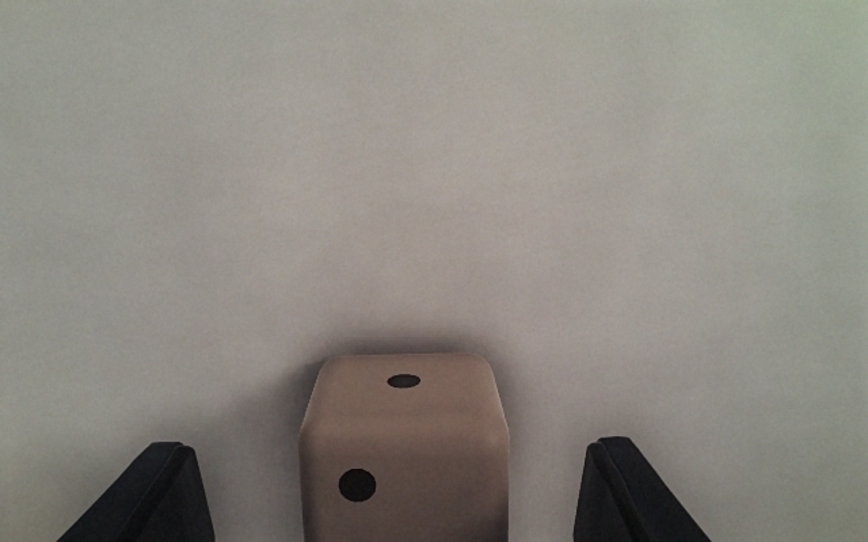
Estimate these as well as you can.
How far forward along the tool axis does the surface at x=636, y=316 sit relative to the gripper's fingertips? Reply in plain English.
2.8 centimetres.
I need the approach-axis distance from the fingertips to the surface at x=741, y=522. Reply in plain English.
It's 1.9 centimetres.
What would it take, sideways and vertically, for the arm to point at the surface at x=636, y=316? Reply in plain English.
That's 4.1 centimetres to the right and 1.4 centimetres up.
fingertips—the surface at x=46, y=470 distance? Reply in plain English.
Around 6.9 centimetres to the surface at x=46, y=470.
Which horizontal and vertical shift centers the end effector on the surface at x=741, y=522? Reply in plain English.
That's 6.5 centimetres to the right and 2.7 centimetres down.
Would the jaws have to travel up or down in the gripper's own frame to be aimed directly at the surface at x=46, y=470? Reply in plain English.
To aim directly at the surface at x=46, y=470, the end effector must shift, in its own frame, down.
